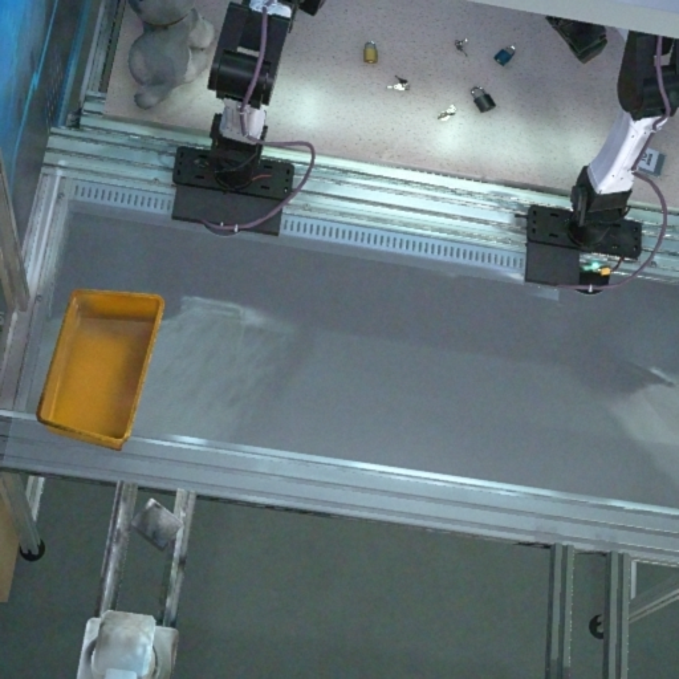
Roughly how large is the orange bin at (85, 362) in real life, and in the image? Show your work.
Actual span ≈ 23.7 cm
Edges: (78, 440), (118, 291)
Apparent span = √((118 - 78)² + (440 - 291)²) = 154 px
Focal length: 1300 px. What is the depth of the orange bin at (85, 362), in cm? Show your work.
Depth = focal length · actual span / apparent span = 1300 · 23.7 / 154 = 200.1 cm
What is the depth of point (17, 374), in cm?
202.0
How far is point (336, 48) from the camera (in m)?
2.329
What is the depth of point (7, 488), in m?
2.226
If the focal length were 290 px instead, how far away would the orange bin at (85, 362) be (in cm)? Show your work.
Depth = focal length · actual span / apparent span = 290 · 23.7 / 154 = 44.6 cm
